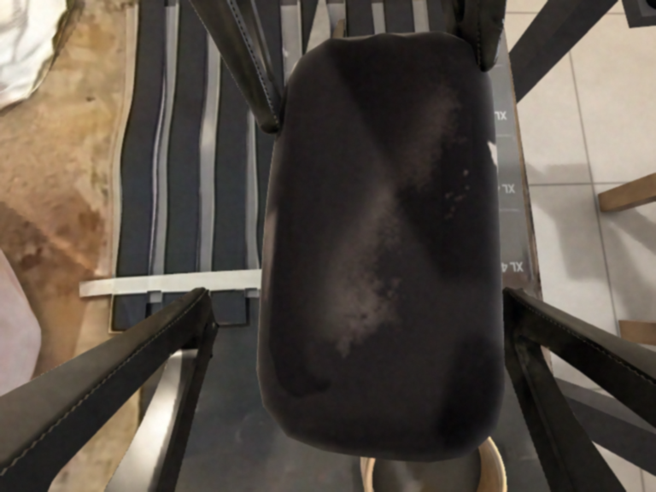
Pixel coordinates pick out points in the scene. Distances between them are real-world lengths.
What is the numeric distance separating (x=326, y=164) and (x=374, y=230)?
0.067 ft

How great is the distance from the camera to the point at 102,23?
28.4 cm

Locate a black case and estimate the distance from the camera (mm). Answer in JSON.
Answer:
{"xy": [364, 120], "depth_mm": 81}

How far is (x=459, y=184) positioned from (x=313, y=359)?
0.051 meters

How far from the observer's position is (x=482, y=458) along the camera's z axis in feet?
0.750

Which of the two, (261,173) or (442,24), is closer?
(261,173)

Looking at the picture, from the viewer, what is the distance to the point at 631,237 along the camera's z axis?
0.678 m

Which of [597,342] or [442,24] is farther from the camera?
[442,24]

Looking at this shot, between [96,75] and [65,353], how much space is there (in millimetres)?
228

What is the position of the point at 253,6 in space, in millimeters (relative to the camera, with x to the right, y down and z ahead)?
(-23, -75, 101)

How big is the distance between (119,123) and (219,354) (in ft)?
0.680

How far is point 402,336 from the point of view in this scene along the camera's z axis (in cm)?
6.8

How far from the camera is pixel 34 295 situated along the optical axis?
0.815ft

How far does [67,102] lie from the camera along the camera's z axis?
0.273 meters

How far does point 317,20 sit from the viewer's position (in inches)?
10.63

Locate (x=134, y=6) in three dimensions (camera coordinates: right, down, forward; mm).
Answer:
(-171, -212, 287)

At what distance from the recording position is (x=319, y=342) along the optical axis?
0.070 metres

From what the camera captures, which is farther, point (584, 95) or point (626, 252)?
point (584, 95)
